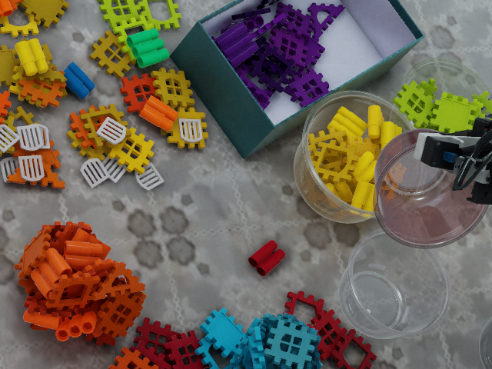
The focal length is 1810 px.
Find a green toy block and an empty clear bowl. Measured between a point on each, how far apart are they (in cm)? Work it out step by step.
Green toy block: at (147, 45), depth ≈ 227.9 cm
Empty clear bowl: at (400, 285), depth ≈ 231.1 cm
Offset across the image ≈ 44.4 cm
Depth offset = 231.1 - 227.9 = 3.2 cm
Straight-line distance = √(offset across the image² + depth offset²) = √(44.4² + 3.2²) = 44.5 cm
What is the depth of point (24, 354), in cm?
208.4
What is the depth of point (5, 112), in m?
2.171
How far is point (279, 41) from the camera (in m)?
2.366
